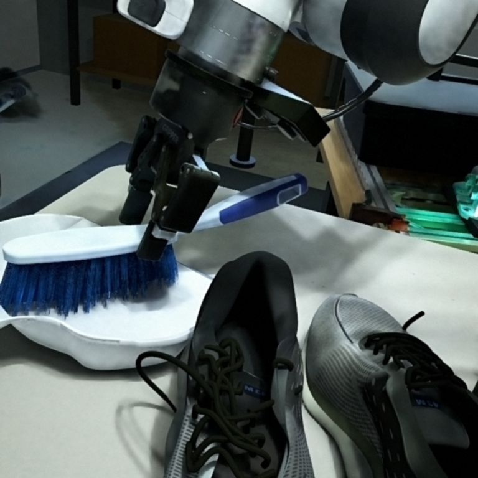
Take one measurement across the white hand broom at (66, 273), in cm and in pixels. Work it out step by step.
True size ≈ 15.8 cm
Edge pixels: (1, 279), (176, 265)
Size in the image = √((176 - 1)² + (279 - 265)²) = 176 px
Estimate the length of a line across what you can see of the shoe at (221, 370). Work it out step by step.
True size ≈ 12.1 cm
Edge pixels: (142, 379), (303, 362)
Size in the image = √((303 - 142)² + (379 - 362)²) = 162 px
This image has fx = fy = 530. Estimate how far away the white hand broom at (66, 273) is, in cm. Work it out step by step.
Distance = focal length × true size / size in the image = 530 × 15.8 / 176 = 47.6 cm
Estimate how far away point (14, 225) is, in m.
0.540
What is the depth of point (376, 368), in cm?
36.7
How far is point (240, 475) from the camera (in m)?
0.270
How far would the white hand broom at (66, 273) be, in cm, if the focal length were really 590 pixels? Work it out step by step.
Distance = focal length × true size / size in the image = 590 × 15.8 / 176 = 53.0 cm
